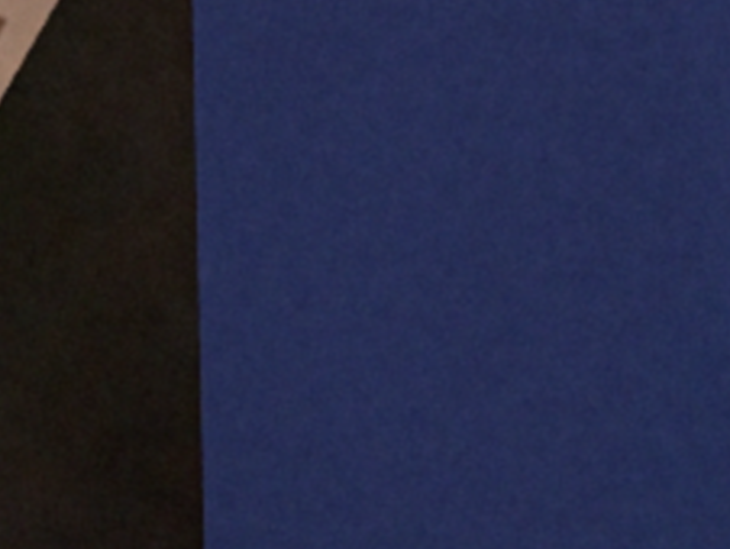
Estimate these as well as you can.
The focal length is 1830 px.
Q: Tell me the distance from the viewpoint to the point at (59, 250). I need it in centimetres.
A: Around 63.4 cm.
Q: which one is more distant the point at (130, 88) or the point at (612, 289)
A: The point at (130, 88).
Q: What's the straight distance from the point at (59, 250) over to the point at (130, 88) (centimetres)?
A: Around 6.5 cm.
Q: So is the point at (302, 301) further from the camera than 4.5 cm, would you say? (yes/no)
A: Yes.
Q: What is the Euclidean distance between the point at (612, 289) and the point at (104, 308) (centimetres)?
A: Around 56.5 cm.
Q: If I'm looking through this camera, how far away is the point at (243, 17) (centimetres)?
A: Around 9.1 cm.
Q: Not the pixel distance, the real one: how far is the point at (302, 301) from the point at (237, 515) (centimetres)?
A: Around 1.1 cm.
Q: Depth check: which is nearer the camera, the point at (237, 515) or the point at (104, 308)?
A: The point at (237, 515).
